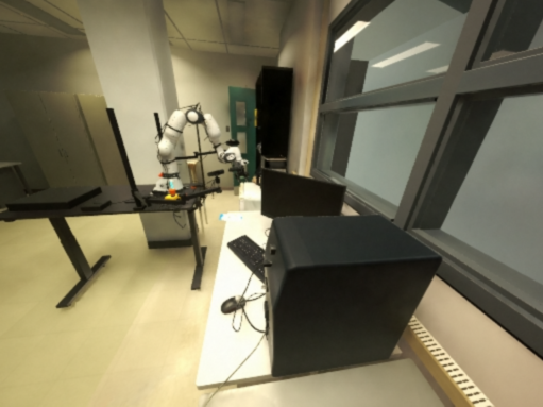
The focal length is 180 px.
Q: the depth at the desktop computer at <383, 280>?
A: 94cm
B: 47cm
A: B
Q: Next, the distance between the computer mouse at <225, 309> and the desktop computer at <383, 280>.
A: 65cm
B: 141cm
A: A
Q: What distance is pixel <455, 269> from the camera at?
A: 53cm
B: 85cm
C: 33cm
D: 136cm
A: A
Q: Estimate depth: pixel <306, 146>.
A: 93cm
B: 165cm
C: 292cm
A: B
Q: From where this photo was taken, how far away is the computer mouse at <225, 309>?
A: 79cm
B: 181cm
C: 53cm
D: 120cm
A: A
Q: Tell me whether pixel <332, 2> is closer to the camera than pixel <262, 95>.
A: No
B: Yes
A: B
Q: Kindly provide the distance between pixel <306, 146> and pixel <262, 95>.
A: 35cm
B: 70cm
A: B
